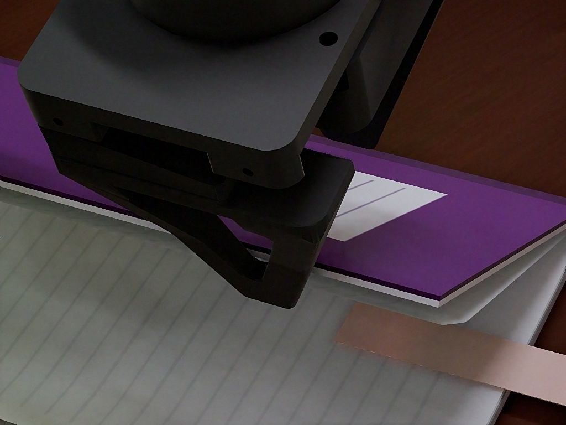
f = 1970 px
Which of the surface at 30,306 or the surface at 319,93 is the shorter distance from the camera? the surface at 319,93
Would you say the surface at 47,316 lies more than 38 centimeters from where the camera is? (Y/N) Y
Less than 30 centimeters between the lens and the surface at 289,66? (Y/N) N
